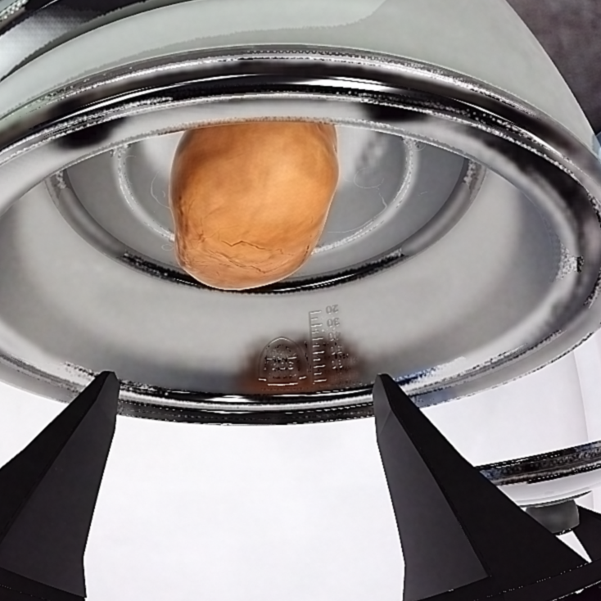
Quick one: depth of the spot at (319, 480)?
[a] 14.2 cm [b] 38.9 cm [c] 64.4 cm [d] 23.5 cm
[c] 64.4 cm
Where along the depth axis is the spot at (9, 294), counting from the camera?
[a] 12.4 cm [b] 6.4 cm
[a] 12.4 cm
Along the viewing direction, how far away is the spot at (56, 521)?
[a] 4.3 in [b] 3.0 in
[b] 3.0 in
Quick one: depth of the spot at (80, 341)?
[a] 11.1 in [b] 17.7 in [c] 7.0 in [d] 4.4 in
[c] 7.0 in
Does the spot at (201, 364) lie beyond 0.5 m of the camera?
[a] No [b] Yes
[a] No
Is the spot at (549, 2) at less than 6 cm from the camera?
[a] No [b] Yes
[a] No
